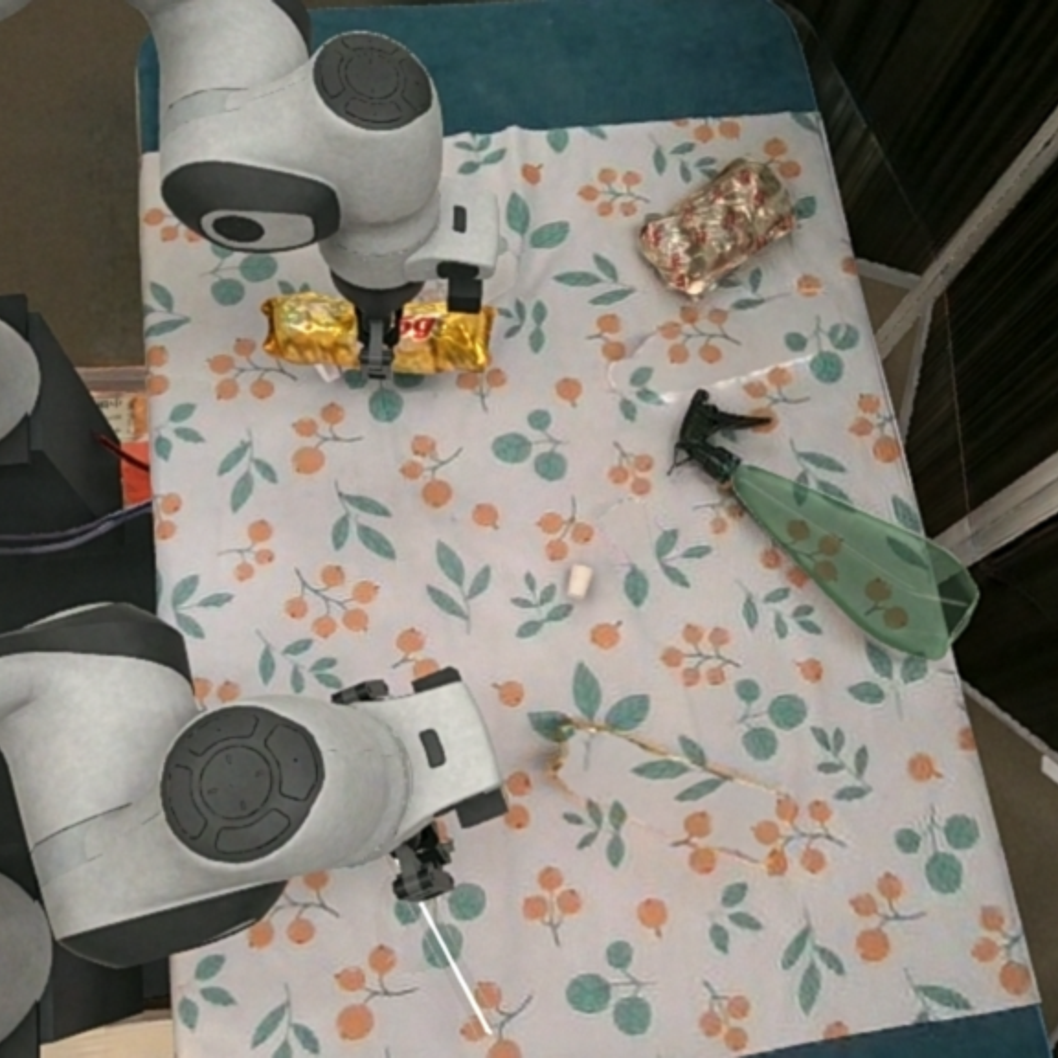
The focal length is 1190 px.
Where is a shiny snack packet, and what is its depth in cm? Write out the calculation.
Pixel: (742, 199)
Edges: (694, 192), (745, 260)
Size in pixels = √((745 − 694)² + (260 − 192)²) = 85 px
Actual size ≈ 8.6 cm
Depth = focal length × actual size ÷ size in pixels = 1190 × 8.6 ÷ 85 = 120.4 cm
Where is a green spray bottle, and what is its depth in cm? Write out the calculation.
Pixel: (939, 592)
Edges: (754, 515), (967, 622)
Size in pixels = √((967 − 754)² + (622 − 515)²) = 238 px
Actual size ≈ 20.3 cm
Depth = focal length × actual size ÷ size in pixels = 1190 × 20.3 ÷ 238 = 101.5 cm
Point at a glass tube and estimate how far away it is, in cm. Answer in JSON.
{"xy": [439, 930], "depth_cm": 95.3}
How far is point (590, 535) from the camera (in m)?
1.091
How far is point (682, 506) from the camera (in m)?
1.107
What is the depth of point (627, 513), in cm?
110.0
